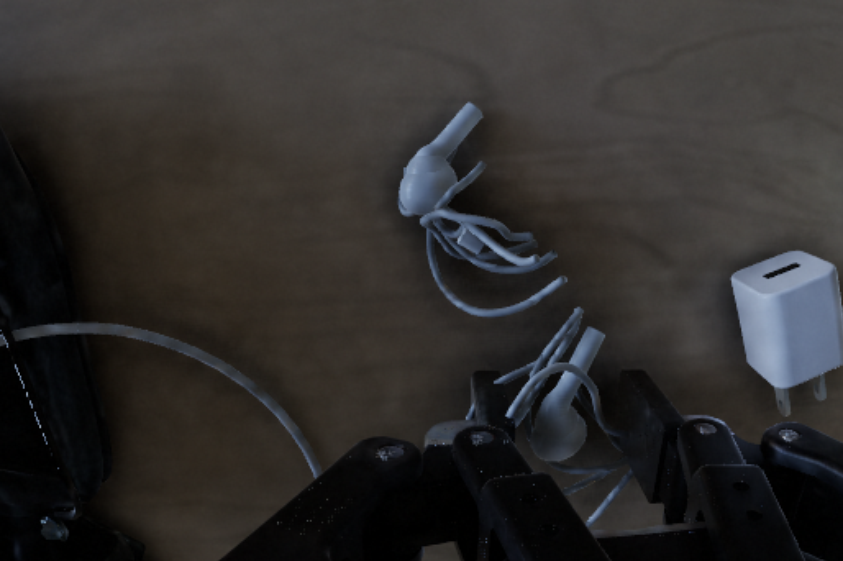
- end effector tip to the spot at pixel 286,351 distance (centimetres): 7.7
